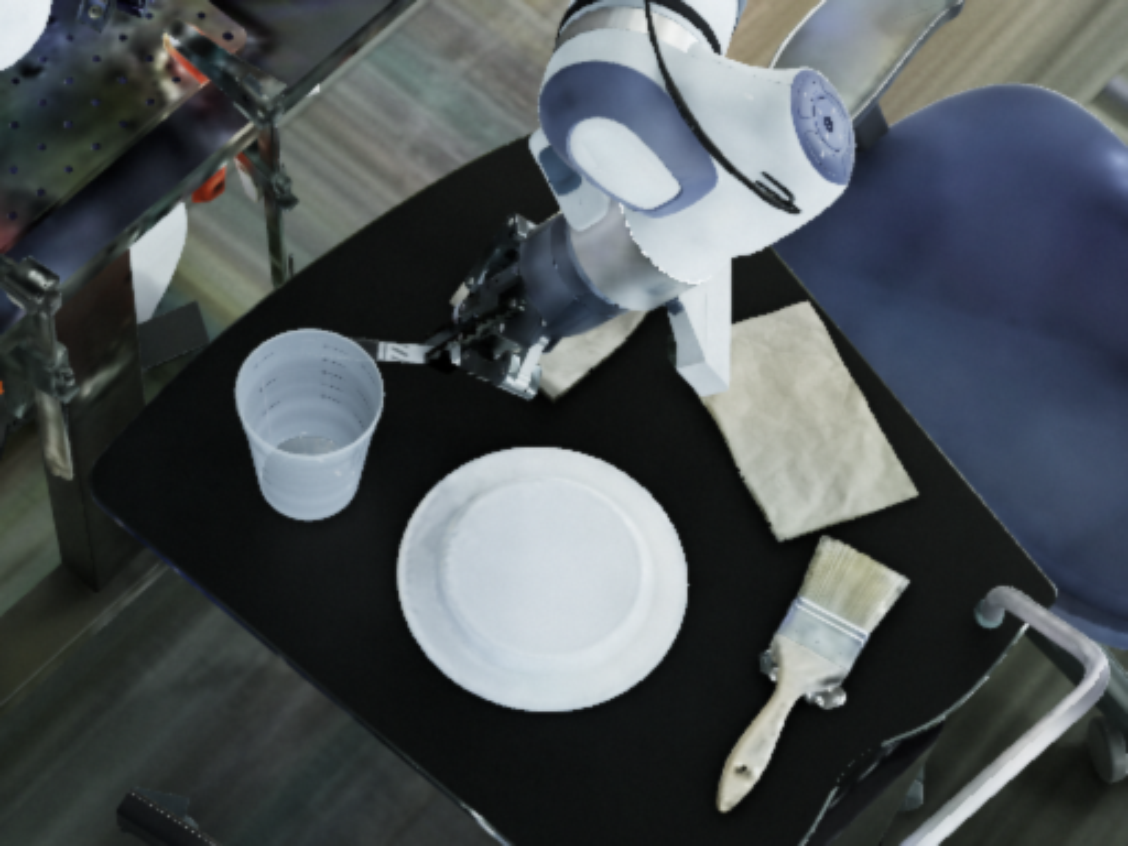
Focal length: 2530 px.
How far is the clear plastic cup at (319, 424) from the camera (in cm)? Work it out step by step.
Actual size ≈ 8.6 cm
Opposite edges: (242, 424), (376, 424)
Size in pixels = 376 − 242 = 134 px
Distance = focal length × actual size ÷ size in pixels = 2530 × 8.6 ÷ 134 = 162.4 cm
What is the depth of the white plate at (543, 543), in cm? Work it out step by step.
Actual size ≈ 19.1 cm
Opposite edges: (396, 579), (686, 579)
Size in pixels = 686 − 396 = 290 px
Distance = focal length × actual size ÷ size in pixels = 2530 × 19.1 ÷ 290 = 166.6 cm
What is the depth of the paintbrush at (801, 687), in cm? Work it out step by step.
Actual size ≈ 5.7 cm
Opposite edges: (760, 664), (837, 707)
Size in pixels = √((837 − 760)² + (707 − 664)²) = 88 px
Distance = focal length × actual size ÷ size in pixels = 2530 × 5.7 ÷ 88 = 163.9 cm
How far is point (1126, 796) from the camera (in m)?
2.379
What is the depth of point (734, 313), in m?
1.775
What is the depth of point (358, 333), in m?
1.739
